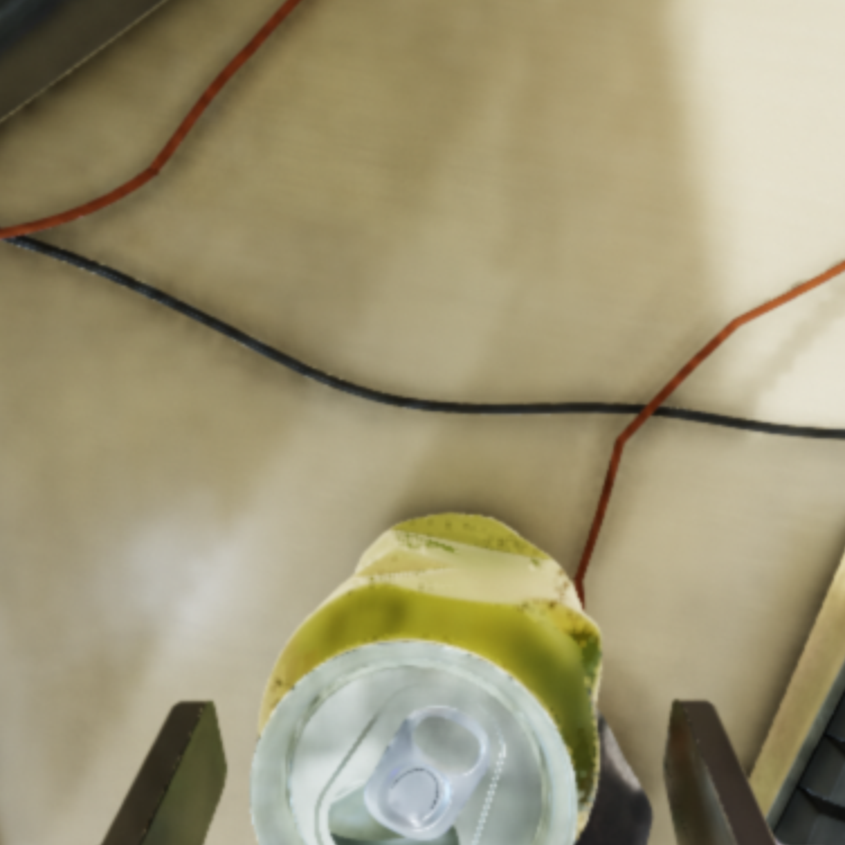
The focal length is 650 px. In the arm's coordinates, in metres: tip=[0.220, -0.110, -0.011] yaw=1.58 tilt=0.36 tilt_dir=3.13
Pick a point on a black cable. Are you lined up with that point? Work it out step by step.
Black cable: pixel (23, 243)
Where the gripper would land: (447, 589)
Offset right in the picture ≈ -0.128 m
Offset up in the picture ≈ 0.107 m
Picture right, in the arm's axes = (cos(yaw), sin(yaw)) = (cos(1.58), sin(1.58)) = (-0.009, 1.000)
Picture up, in the arm's axes = (-sin(yaw), cos(yaw)) = (-1.000, -0.009)
Move = offset right × picture right + offset up × picture up = -0.128 × (-0.009, 1.000) + 0.107 × (-1.000, -0.009) = (-0.106, -0.129) m
New position = tip + move = (0.220, -0.110) + (-0.106, -0.129) = (0.114, -0.239) m
Distance to move = √((-0.106)² + (-0.129)²) = 0.167 m
Lined up (within 0.02 m)? 0.167 ≥ 0.02, so no
